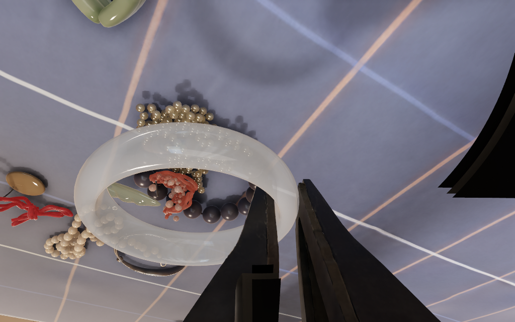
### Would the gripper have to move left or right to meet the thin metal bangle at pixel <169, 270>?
The thin metal bangle at pixel <169, 270> is positioned to the gripper's left.

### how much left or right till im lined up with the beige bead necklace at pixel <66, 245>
To line the gripper up with the beige bead necklace at pixel <66, 245>, it needs to move 6.3 inches to the left.

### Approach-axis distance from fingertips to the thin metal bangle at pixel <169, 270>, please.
In the pointing direction, the distance still to close between the jaws and the thin metal bangle at pixel <169, 270> is 2.1 inches.

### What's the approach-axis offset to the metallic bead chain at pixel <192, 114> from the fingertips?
The metallic bead chain at pixel <192, 114> lies ahead of the gripper tips, along the gripper axis, by 2.1 inches.

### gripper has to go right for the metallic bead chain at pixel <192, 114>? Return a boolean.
False

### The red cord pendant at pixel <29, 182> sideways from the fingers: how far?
The arm's lateral step to align the jaws with the red cord pendant at pixel <29, 182> is 6.4 inches to the left.

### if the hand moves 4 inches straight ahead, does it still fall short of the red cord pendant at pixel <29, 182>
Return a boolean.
False

